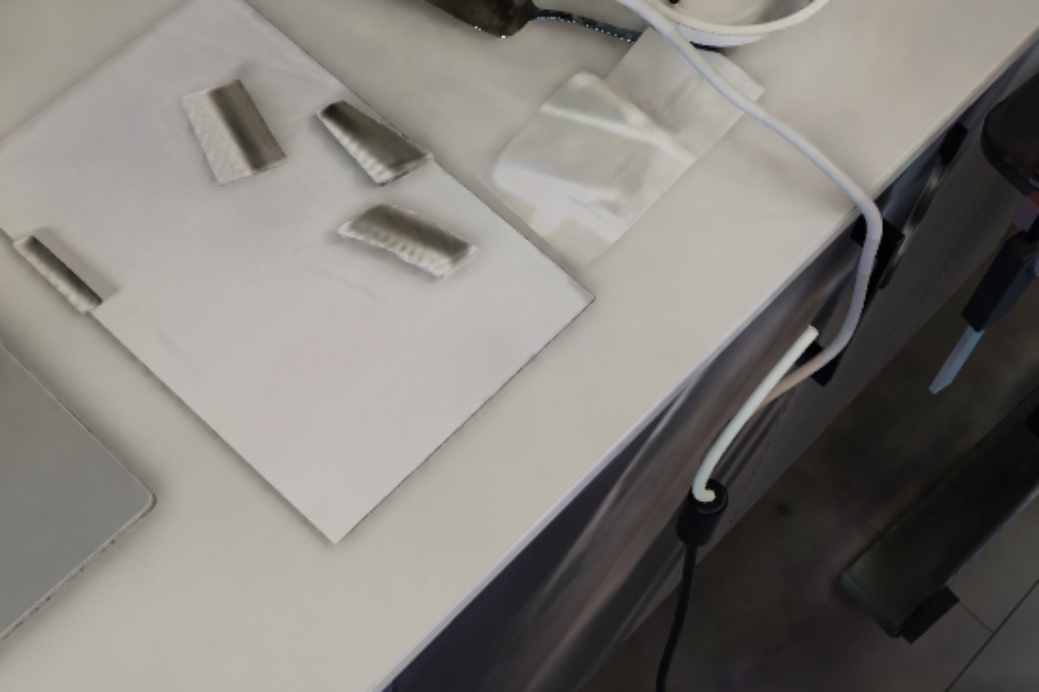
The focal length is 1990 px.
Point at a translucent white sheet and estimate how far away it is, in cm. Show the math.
Location: (577, 172)
Edges: (556, 91), (660, 195)
Size in pixels = √((660 − 556)² + (195 − 91)²) = 147 px
Real size ≈ 8.9 cm
Depth = focal length × real size ÷ size in pixels = 1990 × 8.9 ÷ 147 = 120.5 cm
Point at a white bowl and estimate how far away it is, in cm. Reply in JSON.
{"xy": [749, 6], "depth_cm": 121.1}
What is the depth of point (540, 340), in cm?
108.8
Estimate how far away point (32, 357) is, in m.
1.070
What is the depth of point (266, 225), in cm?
111.4
